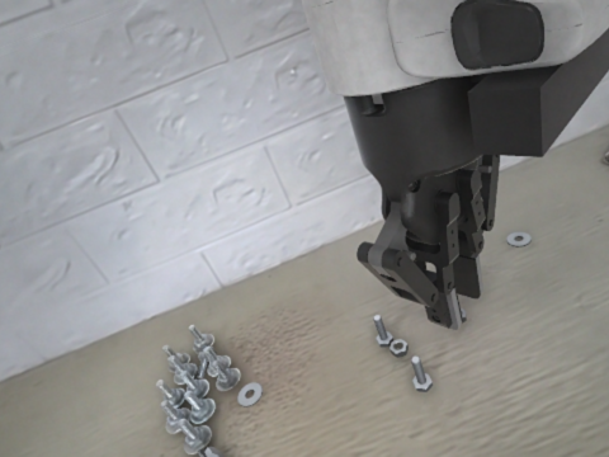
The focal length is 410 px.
what is distance of the silver bolt @ (421, 380) to the camera
Answer:
26.4 centimetres
Depth estimate for pixel (201, 173), please.
Answer:
39.5 centimetres
I want to know how far pixel (274, 312) is from the silver bolt @ (421, 380).
Answer:
16.2 centimetres
How far back is pixel (274, 312) relative to pixel (517, 42), as seen by the camera?
Answer:
25.0 centimetres
How much extra distance from the camera does pixel (293, 90) have compared with pixel (598, 342)?
Answer:
12.5 centimetres
distance from camera to pixel (501, 225)?
Answer:
37.4 centimetres
Compute the depth of pixel (226, 392) in camera coordinates.
Answer:
32.8 centimetres
